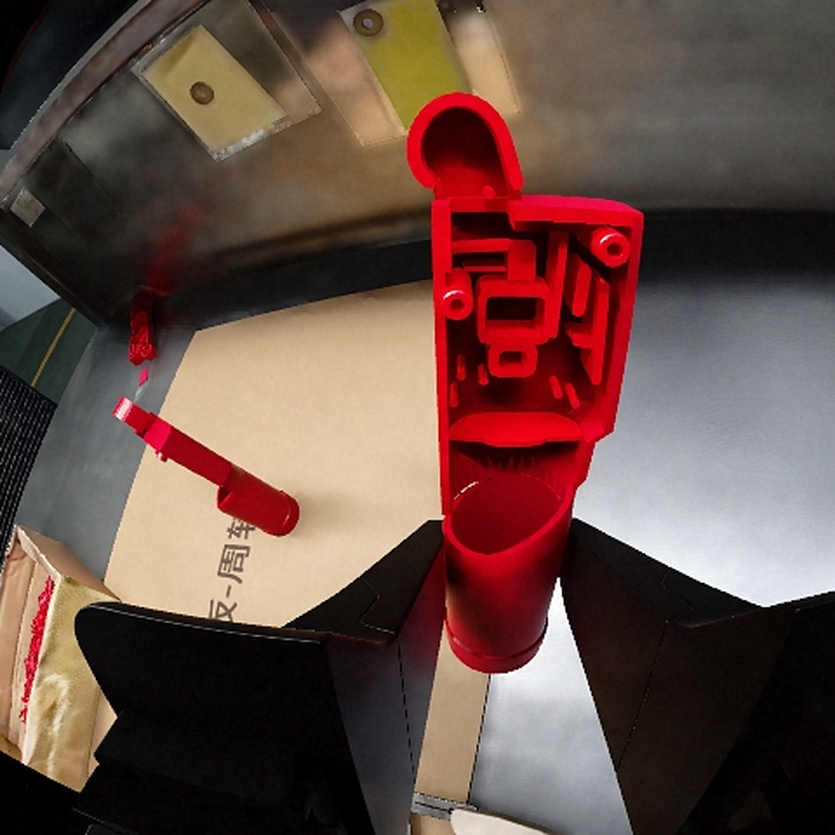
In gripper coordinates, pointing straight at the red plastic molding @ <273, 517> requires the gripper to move down.
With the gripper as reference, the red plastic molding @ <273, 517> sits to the left.
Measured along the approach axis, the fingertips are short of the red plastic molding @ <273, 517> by 0.13 m.
